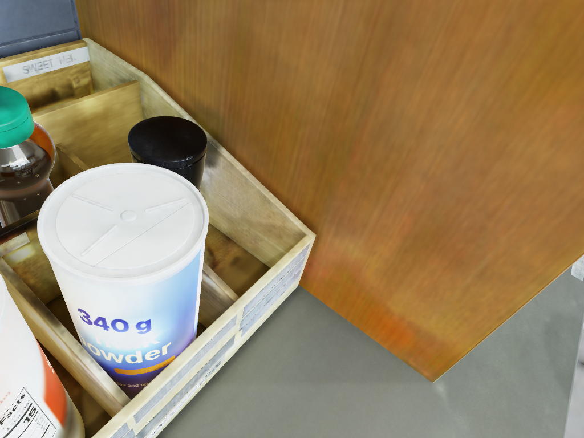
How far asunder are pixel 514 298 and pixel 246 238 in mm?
247

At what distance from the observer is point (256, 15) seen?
278mm

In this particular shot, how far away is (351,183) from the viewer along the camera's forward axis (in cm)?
30.7

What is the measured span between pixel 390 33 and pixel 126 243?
186 millimetres

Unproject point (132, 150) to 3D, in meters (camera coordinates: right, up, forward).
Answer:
(-0.116, 0.050, 0.288)

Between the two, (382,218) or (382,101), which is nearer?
(382,101)

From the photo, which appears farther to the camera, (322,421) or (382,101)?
(322,421)

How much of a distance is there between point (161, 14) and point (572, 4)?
292 mm

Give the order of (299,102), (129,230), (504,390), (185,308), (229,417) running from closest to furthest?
(129,230) → (185,308) → (299,102) → (229,417) → (504,390)

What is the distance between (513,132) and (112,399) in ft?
0.93

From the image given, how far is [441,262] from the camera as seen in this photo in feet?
0.96

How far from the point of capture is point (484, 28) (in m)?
0.20

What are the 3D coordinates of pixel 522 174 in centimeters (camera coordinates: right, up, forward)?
(13.3, 2.5, 22.8)

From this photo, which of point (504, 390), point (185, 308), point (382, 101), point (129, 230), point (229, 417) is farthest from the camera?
point (504, 390)

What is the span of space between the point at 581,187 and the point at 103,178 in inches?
10.10

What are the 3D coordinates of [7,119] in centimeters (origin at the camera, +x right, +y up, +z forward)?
(-17.0, 5.9, 23.6)

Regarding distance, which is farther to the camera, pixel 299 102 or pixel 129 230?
pixel 299 102

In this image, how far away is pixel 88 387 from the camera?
0.28m

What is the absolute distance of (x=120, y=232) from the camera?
0.622 ft

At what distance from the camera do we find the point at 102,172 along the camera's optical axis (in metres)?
0.21

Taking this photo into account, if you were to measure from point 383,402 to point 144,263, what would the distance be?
0.27 metres

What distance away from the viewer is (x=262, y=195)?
36.1cm

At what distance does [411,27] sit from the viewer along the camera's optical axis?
0.22 metres
